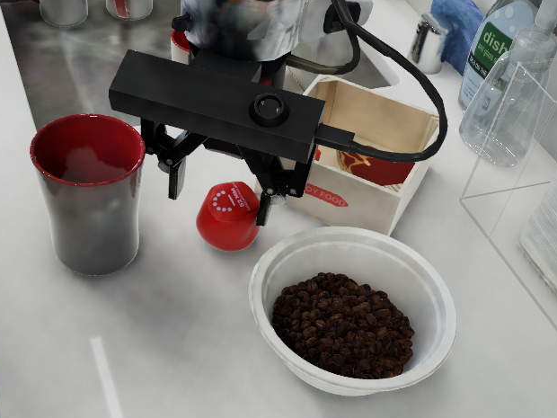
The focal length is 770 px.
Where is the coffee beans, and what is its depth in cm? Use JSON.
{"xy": [337, 306], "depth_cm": 60.8}
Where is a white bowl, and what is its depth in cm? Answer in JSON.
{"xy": [377, 257], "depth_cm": 62.7}
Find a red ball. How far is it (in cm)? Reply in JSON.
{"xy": [235, 202], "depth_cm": 65.8}
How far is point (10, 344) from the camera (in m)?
0.60
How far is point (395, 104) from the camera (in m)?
0.74
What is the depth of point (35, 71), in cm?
113.8
